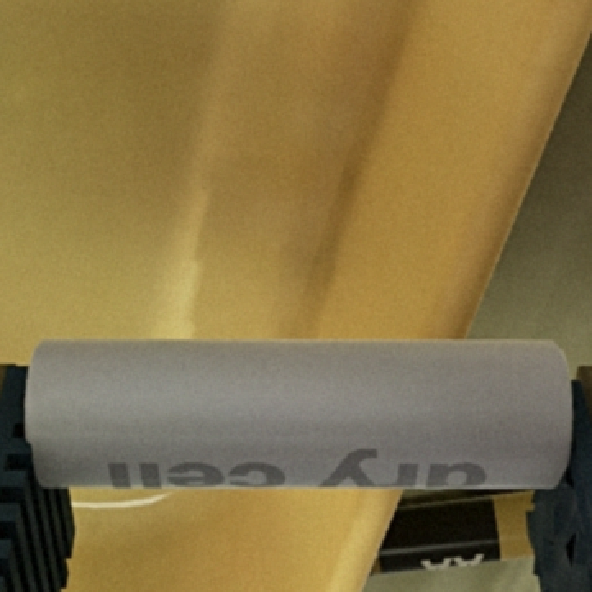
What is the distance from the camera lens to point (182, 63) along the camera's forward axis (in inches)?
8.62

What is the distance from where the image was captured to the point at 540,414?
0.112 metres

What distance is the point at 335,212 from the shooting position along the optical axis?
0.229 meters

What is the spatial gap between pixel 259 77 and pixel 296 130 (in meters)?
0.012

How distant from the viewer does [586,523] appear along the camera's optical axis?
0.355 ft

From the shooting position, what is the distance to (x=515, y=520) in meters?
0.263

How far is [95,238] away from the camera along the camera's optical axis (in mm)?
237

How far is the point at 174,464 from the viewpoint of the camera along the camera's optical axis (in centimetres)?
11.3

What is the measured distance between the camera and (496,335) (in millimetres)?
252

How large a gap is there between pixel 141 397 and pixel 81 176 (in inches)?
4.90

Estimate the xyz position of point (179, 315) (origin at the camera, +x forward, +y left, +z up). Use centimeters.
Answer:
(24.6, 2.3, -0.4)

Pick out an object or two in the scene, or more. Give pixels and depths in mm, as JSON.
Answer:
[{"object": "white battery", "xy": [418, 430], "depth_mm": 112}]

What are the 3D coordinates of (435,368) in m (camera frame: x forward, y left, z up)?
(0.114, -0.013, -0.007)
